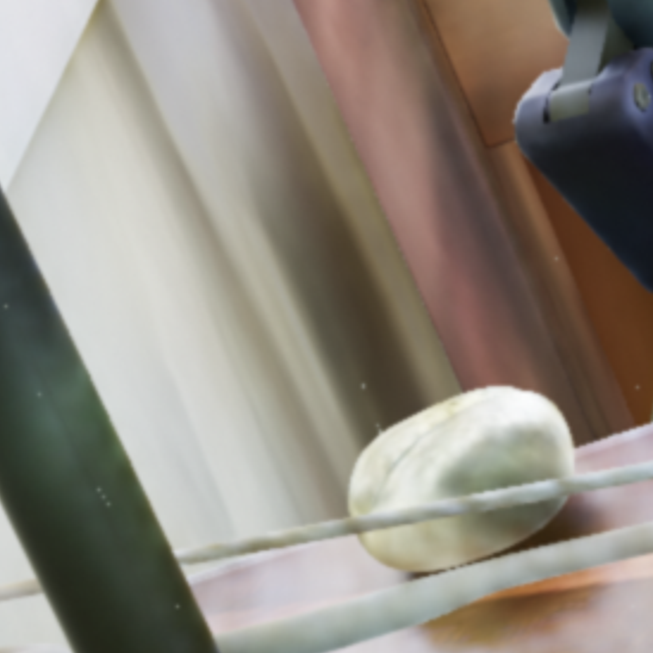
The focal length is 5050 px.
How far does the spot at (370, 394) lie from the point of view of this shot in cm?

203 centimeters.

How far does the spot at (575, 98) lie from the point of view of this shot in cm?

101 centimeters.

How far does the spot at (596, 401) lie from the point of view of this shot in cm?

191 centimeters.

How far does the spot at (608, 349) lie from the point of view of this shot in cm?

200 centimeters.

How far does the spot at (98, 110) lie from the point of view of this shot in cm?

180 centimeters.

